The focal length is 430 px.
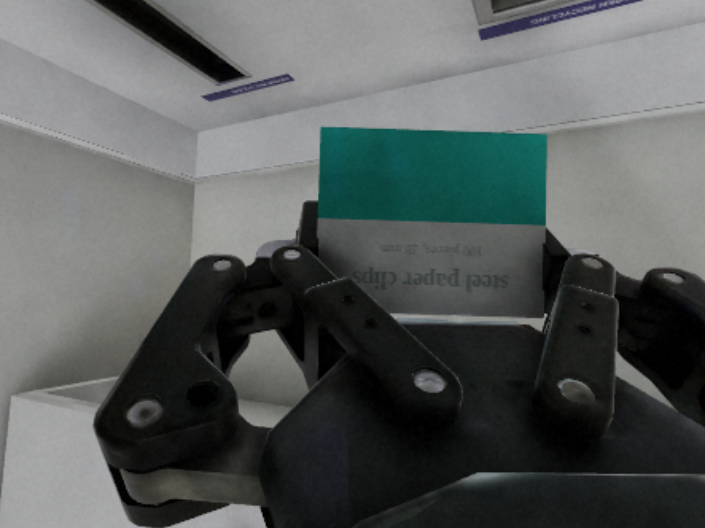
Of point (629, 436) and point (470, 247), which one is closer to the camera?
point (629, 436)

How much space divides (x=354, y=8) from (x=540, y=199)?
45.9 centimetres

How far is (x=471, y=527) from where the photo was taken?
0.139 feet

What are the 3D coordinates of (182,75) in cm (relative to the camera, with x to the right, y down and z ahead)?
(-26.5, -29.4, 64.0)

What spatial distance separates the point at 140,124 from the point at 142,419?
80.0 centimetres

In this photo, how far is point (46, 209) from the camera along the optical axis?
2.034 ft

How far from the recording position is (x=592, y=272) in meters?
0.119

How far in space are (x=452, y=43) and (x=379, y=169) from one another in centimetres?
52.6

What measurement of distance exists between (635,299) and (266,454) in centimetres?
10.3

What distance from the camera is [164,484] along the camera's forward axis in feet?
0.250

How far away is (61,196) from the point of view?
0.639 metres

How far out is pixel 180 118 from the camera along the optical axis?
799 mm

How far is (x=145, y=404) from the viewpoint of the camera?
0.074 meters

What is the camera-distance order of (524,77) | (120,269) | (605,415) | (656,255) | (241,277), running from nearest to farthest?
(605,415), (241,277), (656,255), (524,77), (120,269)

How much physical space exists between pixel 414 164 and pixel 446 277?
3.6 centimetres

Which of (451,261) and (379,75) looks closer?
(451,261)

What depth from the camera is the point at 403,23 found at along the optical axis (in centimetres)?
52.4

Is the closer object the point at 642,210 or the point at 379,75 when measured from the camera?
the point at 642,210

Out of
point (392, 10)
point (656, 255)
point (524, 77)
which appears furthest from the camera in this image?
point (524, 77)

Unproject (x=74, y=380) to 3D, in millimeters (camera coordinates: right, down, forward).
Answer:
(-438, 181, 660)

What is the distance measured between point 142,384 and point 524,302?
0.109m

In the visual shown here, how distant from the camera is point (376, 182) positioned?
0.133 metres

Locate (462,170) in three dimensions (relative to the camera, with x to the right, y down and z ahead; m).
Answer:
(0.034, -0.029, 0.135)
